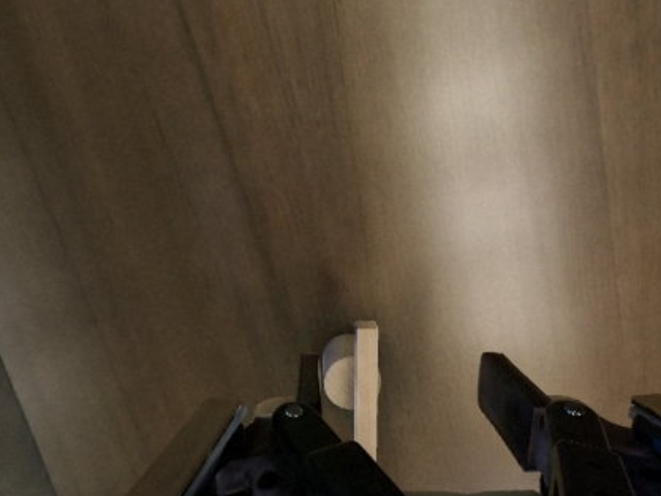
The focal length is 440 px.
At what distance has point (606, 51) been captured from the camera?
0.726ft

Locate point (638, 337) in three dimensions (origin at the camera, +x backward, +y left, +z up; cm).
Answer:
(-25.1, -17.1, -5.0)

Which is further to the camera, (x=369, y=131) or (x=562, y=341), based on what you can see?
(x=562, y=341)

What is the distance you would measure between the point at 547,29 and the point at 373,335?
6.70 inches

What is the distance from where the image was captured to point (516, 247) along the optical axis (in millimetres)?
239

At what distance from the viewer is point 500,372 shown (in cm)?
14.6

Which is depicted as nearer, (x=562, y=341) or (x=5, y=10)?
(x=5, y=10)

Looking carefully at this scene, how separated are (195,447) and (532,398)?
0.301 feet

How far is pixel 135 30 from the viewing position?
21.3 centimetres

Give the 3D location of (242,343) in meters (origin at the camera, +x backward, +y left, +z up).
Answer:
(-0.245, 0.050, -0.054)

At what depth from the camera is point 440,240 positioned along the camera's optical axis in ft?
0.778

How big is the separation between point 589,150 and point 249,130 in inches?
6.84

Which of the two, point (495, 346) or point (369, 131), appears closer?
point (369, 131)

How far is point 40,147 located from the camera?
0.728 feet

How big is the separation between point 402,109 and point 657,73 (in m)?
0.126

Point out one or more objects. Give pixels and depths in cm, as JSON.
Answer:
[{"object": "natural cylinder block", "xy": [340, 357], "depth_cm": 21.8}]

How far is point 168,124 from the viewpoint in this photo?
0.727 ft

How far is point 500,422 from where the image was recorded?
14.3 cm
